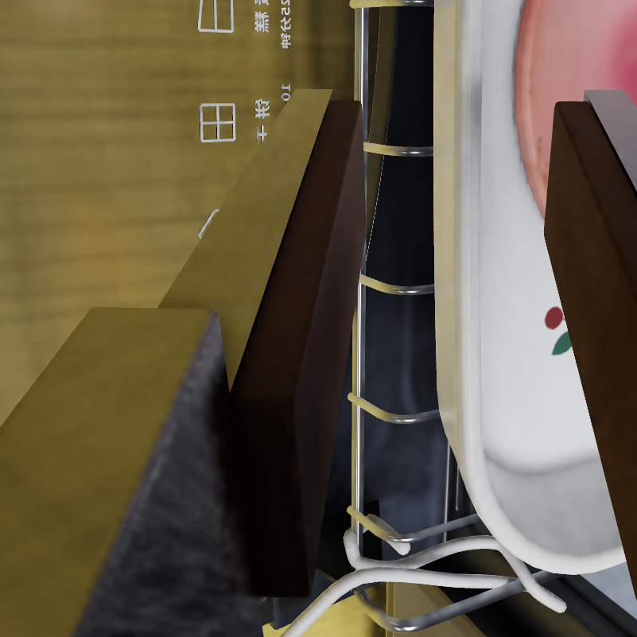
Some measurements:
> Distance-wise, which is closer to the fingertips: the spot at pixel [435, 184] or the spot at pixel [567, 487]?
The spot at pixel [435, 184].
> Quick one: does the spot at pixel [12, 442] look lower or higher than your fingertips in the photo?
Lower.
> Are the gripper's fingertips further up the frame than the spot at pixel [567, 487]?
Yes.
